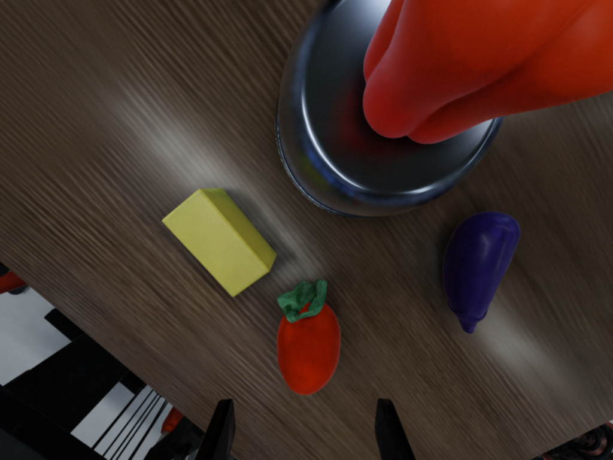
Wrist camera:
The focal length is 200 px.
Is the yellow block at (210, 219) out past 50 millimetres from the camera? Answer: Yes.
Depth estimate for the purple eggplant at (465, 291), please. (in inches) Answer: Depth: 5.0 inches.
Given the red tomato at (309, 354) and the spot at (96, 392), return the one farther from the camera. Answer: Looks like the spot at (96, 392).
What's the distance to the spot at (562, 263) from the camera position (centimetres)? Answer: I'd estimate 14.7 centimetres.
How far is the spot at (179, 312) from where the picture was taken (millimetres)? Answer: That's 155 millimetres.
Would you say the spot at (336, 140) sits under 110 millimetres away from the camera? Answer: Yes.
